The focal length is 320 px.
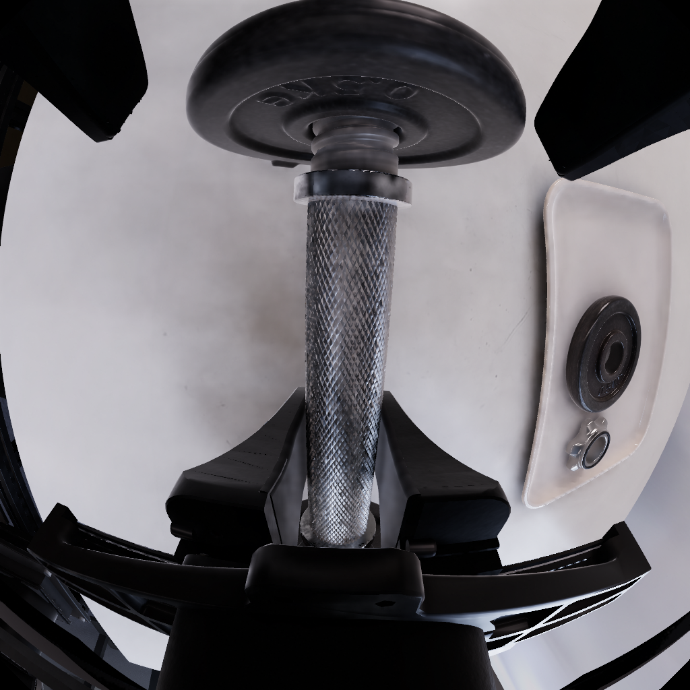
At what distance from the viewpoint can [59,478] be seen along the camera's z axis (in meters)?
0.16

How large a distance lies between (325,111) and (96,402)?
19.7 centimetres

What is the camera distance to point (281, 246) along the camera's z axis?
0.15m

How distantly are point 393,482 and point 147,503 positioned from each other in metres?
0.20

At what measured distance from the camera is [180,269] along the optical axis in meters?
0.15

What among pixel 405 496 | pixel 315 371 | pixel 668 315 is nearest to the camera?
pixel 405 496

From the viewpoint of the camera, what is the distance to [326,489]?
10.3 centimetres

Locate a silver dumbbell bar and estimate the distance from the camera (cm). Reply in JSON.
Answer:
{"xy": [354, 199], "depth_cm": 7.3}

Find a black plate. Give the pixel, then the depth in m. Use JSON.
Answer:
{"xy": [351, 46], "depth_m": 0.035}

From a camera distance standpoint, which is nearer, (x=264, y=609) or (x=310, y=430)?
(x=264, y=609)

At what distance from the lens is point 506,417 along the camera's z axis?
201 millimetres

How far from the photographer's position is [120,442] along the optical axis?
0.537 ft

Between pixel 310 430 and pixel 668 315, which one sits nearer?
pixel 310 430

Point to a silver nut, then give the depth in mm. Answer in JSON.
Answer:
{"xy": [591, 435], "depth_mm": 203}

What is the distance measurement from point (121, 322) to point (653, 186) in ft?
1.44

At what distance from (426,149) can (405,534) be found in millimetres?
113

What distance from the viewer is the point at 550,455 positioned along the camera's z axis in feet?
0.71

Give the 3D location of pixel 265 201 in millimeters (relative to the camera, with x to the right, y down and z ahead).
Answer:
(-39, -71, 145)

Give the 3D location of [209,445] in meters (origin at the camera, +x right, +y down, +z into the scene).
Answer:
(-0.081, 0.060, 0.173)

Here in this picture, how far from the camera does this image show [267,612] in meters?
0.03
